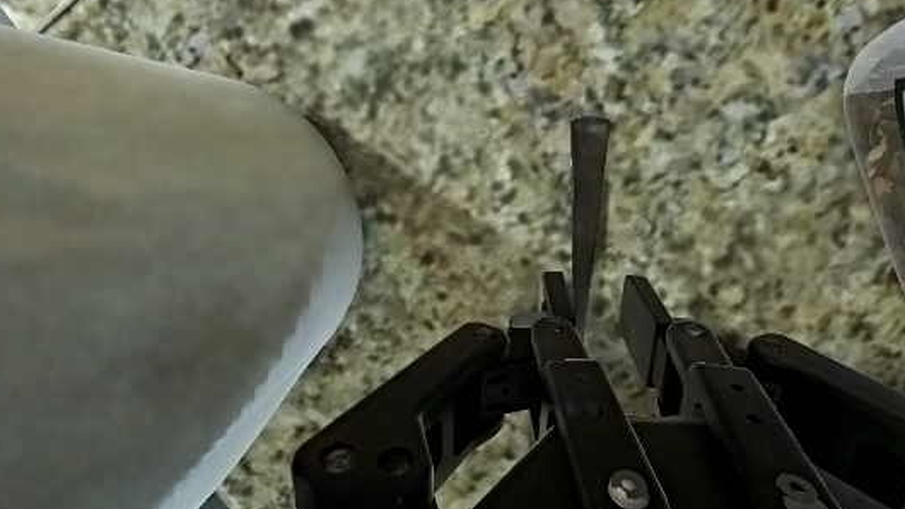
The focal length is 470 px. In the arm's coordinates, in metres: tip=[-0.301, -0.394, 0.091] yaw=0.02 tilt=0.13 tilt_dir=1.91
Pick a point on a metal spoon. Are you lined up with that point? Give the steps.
Metal spoon: pixel (584, 204)
Where the gripper would land: (582, 278)
Gap right in the picture ≈ 0.000 m
Gap up in the picture ≈ 0.031 m
Picture right, in the arm's axes = (cos(yaw), sin(yaw)) = (cos(0.02), sin(0.02)) = (1.000, 0.020)
Picture up, in the arm's axes = (-sin(yaw), cos(yaw)) = (-0.020, 1.000)
Move = gap right · picture right + gap up · picture up = 0.000 · (1.000, 0.020) + 0.031 · (-0.020, 1.000) = (-0.001, 0.031) m
Target = tip + move = (-0.301, -0.394) + (-0.001, 0.031) = (-0.302, -0.363) m
Length of the move = √((-0.001)² + 0.031²) = 0.031 m
Lined up (within 0.02 m)? 0.031 ≥ 0.02, so no
